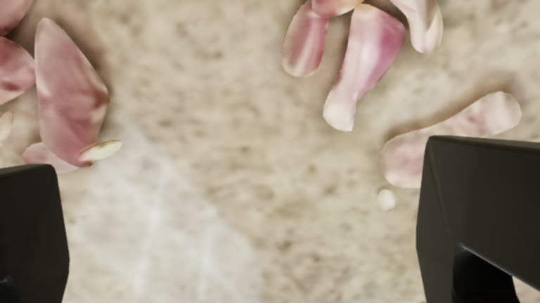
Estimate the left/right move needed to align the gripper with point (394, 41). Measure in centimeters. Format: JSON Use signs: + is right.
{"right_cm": 2.9}
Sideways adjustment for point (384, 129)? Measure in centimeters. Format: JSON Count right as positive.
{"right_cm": 3.0}
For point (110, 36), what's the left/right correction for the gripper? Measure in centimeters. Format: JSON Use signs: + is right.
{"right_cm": -3.0}
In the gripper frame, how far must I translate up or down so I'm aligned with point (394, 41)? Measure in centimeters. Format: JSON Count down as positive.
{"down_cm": -0.2}
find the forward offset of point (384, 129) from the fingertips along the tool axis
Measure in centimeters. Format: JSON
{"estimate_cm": 7.1}
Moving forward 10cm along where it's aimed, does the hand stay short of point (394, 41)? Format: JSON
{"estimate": false}
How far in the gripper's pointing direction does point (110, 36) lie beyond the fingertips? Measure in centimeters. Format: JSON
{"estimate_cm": 6.7}
